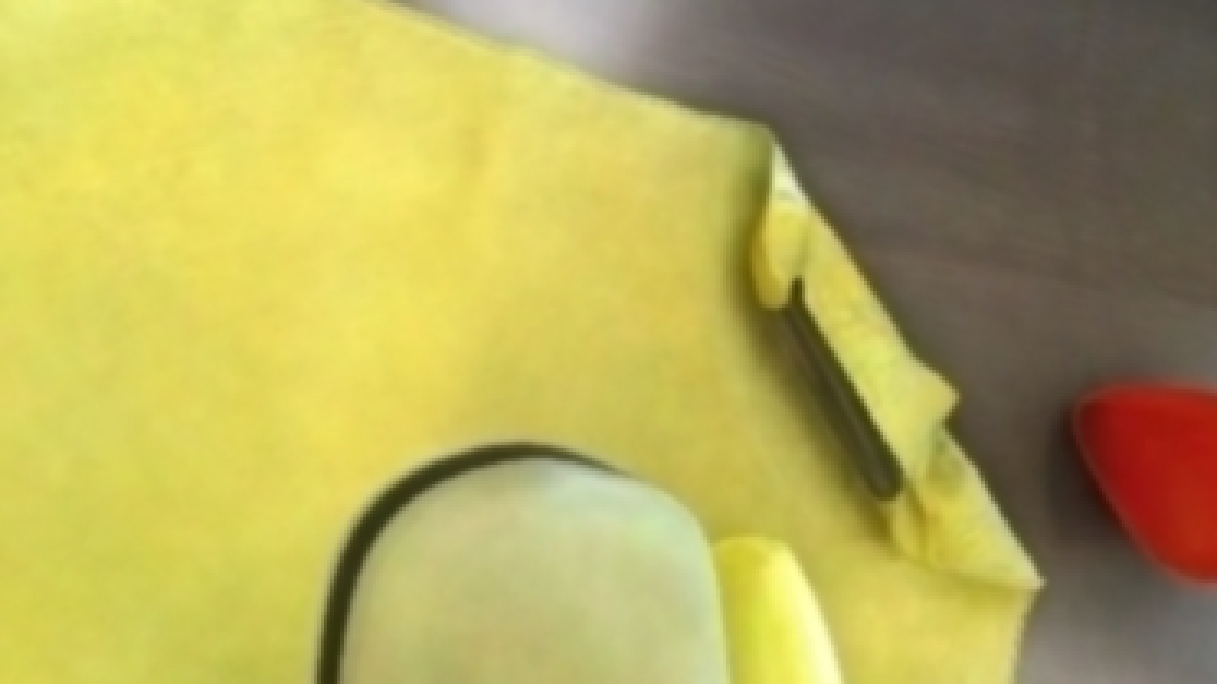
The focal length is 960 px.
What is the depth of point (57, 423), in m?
0.173
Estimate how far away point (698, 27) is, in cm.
21.9
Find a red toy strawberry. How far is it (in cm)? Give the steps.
Position in the image: (1149, 453)
Edge pixels: (1203, 390), (1203, 581)
Apparent span = 581 − 390 = 191 px
True span ≈ 4.0 cm
Distance from the camera = focal length × true span ÷ apparent span = 960 × 4.0 ÷ 191 = 20.1 cm
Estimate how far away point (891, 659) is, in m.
0.206
